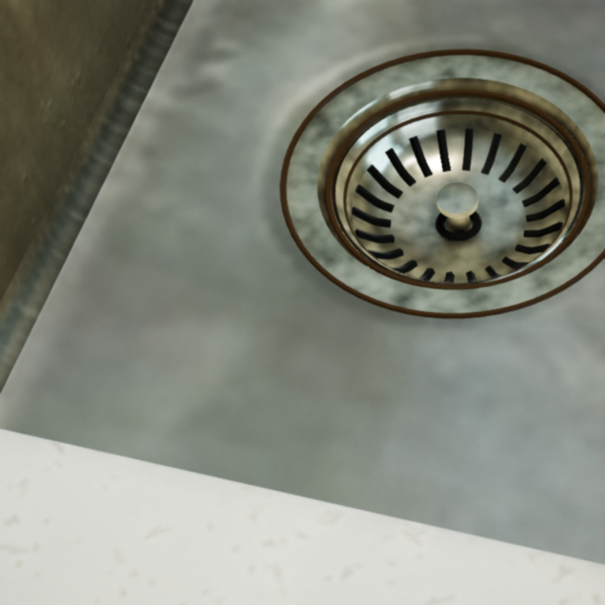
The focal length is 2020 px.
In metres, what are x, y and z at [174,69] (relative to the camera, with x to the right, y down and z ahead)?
(-0.043, -0.078, 0.674)

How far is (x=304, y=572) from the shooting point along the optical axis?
1.021ft

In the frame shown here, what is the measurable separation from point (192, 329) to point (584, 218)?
12.6 centimetres

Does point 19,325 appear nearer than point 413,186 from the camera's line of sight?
Yes

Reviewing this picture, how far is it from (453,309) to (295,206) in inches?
2.53

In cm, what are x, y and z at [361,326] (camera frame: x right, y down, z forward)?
(1.7, 0.7, 60.1)

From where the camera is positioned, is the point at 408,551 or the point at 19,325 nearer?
the point at 408,551

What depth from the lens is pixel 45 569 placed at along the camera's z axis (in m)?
0.32

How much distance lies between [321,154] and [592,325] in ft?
0.36

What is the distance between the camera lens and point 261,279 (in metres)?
0.62

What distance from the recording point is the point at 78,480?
1.067 ft

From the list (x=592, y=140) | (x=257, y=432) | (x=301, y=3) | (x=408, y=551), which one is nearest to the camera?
(x=408, y=551)

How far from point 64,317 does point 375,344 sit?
0.10 metres

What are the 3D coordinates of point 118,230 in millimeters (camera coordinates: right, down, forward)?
(-58, -23, 633)

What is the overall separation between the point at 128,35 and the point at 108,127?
33 millimetres

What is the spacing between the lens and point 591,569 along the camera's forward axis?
0.31 m

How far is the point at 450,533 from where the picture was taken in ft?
1.03

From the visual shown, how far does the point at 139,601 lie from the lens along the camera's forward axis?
311mm

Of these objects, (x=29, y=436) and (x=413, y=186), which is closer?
(x=29, y=436)

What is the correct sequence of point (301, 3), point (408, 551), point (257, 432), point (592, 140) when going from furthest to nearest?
point (301, 3)
point (592, 140)
point (257, 432)
point (408, 551)

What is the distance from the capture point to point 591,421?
57.4cm

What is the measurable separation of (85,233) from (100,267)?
0.59 inches

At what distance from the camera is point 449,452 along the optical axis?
0.57m
